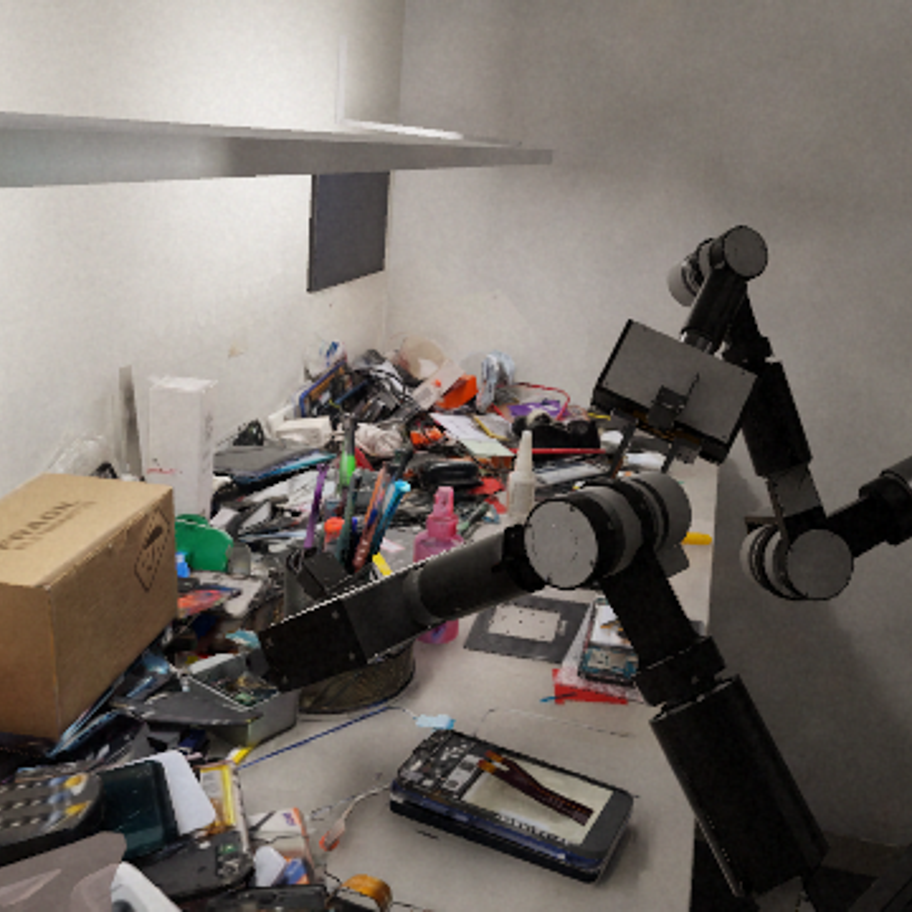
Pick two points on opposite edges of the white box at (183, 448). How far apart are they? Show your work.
Real span ≈ 6.5 cm
Endpoints: (147, 446), (215, 450)
Span in pixels = √((215 − 147)² + (450 − 446)²) = 68 px
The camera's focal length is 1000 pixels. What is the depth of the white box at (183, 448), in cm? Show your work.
Distance from the camera = focal length × real span / span in pixels = 1000 × 6.5 / 68 = 95.6 cm
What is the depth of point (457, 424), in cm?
145.3
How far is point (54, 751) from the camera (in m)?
0.634
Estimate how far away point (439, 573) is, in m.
0.626
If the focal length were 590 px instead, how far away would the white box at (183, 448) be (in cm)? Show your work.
Distance from the camera = focal length × real span / span in pixels = 590 × 6.5 / 68 = 56.4 cm
